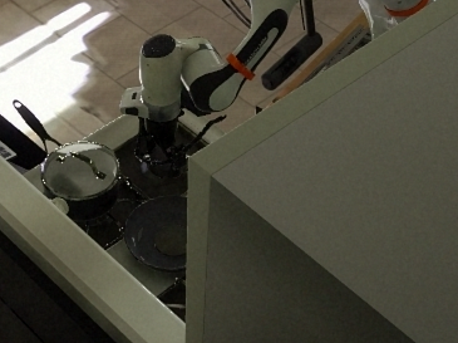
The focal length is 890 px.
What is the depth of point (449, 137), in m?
1.041
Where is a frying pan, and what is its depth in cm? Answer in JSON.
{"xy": [166, 215], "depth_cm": 199.1}
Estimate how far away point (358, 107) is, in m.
1.067
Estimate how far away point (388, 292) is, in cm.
90.1
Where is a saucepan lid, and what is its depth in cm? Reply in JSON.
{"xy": [70, 177], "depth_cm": 188.4}
